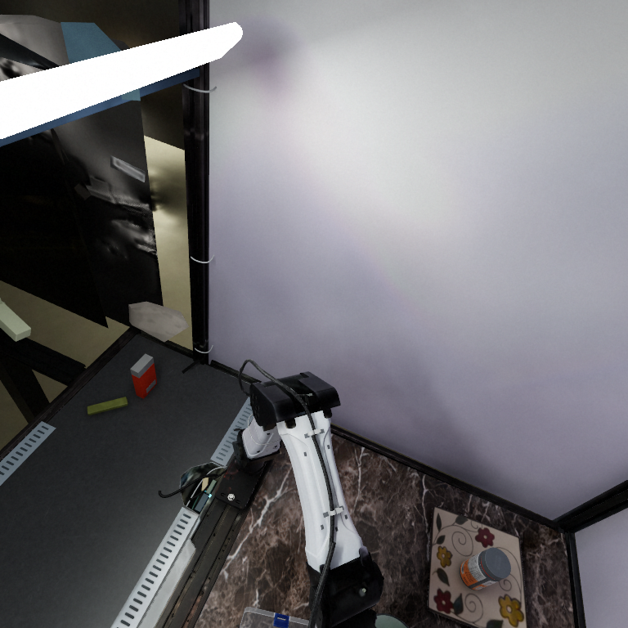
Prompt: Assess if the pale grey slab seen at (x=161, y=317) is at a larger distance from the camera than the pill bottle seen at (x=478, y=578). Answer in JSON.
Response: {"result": true}

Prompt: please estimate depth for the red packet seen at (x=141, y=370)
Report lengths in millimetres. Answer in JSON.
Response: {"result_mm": 897}

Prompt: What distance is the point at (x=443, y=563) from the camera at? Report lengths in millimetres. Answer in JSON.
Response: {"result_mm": 831}

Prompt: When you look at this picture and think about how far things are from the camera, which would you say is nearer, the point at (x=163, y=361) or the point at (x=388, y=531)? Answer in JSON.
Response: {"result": "point at (x=388, y=531)"}

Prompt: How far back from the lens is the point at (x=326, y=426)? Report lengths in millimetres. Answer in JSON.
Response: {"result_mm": 513}

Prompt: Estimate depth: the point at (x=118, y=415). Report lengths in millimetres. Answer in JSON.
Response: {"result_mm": 926}

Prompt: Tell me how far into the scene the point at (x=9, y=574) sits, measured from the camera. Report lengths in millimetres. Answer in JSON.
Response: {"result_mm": 691}

